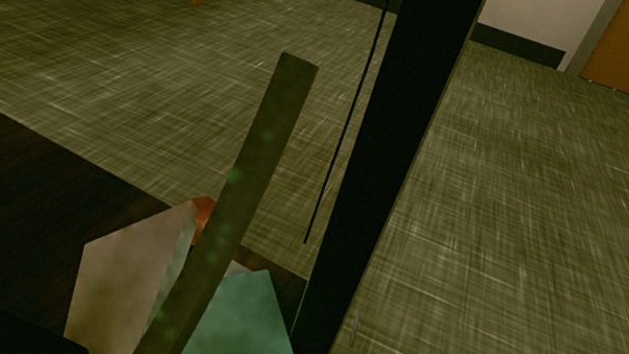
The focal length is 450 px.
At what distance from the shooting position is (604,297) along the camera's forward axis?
922 millimetres

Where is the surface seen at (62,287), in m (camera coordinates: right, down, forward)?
(-0.120, 0.052, 0.220)

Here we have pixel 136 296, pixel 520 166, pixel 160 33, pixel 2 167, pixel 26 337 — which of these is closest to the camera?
pixel 26 337

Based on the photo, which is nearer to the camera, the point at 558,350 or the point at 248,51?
the point at 558,350

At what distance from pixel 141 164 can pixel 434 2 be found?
34.87 inches

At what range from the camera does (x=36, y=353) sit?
0.504 feet

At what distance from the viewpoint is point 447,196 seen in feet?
3.571

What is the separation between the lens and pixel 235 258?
0.845 feet

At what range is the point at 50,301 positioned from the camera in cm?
21.3

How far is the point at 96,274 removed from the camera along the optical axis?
211 millimetres

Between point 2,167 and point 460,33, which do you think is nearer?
point 460,33

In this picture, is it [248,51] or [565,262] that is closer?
[565,262]

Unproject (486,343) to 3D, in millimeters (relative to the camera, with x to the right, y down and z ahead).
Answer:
(284, 274, 755)

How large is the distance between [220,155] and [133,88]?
34.2 cm

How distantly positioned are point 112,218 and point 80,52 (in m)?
1.173

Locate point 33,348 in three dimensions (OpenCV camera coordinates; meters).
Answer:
(-0.093, 0.057, 0.155)

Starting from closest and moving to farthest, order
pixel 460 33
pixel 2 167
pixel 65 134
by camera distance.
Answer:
1. pixel 460 33
2. pixel 2 167
3. pixel 65 134

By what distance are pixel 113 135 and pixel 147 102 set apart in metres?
0.168

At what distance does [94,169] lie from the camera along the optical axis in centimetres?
28.8

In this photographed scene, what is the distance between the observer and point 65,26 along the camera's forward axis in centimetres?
135.3

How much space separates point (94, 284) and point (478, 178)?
44.36 inches

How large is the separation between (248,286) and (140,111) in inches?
37.34

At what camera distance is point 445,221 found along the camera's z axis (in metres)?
1.003
